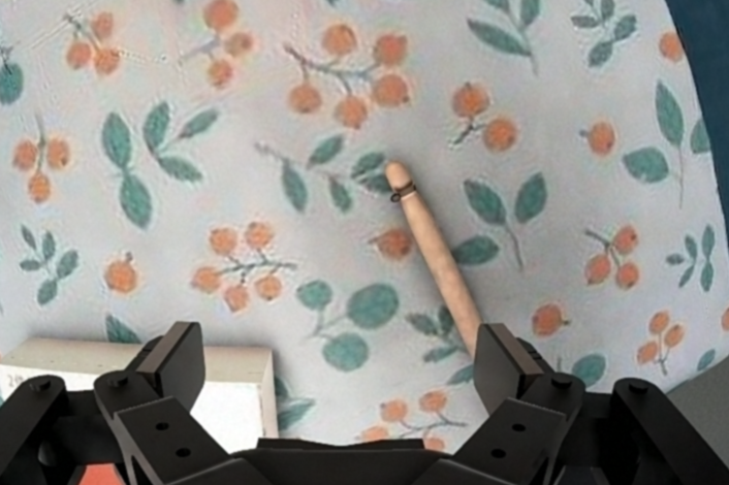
### The product box at (x=83, y=348) within 10 centimetres of the fingers' ends? True or false?
False.

### The wooden rod at (x=450, y=282) within 36 centimetres of the fingers' ends? True or false?
True.

### The spot at (x=42, y=176) within 19 centimetres of the fingers' ends? True or false?
False.

